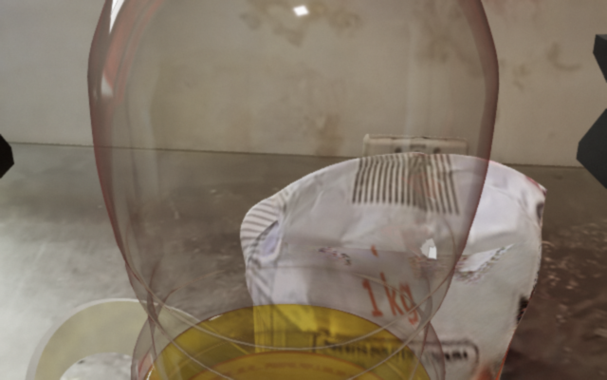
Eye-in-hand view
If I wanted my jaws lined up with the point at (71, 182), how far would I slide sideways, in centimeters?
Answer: Left by 15.6 centimeters
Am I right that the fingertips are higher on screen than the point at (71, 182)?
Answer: Yes
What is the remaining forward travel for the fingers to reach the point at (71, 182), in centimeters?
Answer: About 35.5 centimeters
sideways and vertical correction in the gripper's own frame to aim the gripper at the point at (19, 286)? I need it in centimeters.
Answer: Left by 15.4 centimeters, down by 18.3 centimeters
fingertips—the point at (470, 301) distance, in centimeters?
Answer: About 19.4 centimeters
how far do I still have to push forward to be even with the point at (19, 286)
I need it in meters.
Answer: About 0.232 meters
